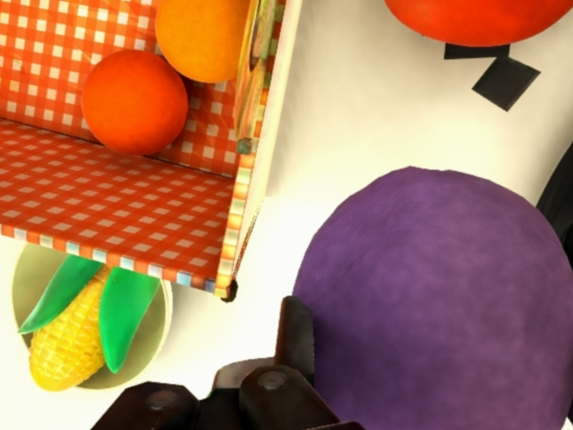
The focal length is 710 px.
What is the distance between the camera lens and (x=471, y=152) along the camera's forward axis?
0.303m

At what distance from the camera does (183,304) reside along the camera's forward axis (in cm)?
35.0

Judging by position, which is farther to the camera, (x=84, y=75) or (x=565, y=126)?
(x=84, y=75)

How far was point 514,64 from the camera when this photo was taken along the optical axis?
0.295 m

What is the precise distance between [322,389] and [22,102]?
0.268m

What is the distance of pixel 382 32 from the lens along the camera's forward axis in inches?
12.15

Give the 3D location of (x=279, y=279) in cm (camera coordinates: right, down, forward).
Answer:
(-0.3, 3.0, 33.5)

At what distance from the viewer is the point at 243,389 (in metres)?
0.120

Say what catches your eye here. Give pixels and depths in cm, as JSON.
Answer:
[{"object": "yellow toy corn cob", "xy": [102, 312], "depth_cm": 31.1}, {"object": "small orange-red toy fruit", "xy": [125, 116], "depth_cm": 29.6}]

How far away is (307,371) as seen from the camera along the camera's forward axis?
5.15 inches

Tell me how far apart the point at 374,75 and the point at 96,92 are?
119 millimetres

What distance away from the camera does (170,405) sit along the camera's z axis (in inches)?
4.51

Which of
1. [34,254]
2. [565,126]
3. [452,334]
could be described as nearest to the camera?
[452,334]

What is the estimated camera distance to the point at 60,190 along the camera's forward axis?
11.42 inches

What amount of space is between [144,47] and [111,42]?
1.7cm

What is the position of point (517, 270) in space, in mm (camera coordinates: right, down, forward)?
(45, 11, 139)

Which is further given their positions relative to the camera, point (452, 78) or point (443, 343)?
point (452, 78)

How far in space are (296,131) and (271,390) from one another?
0.710ft
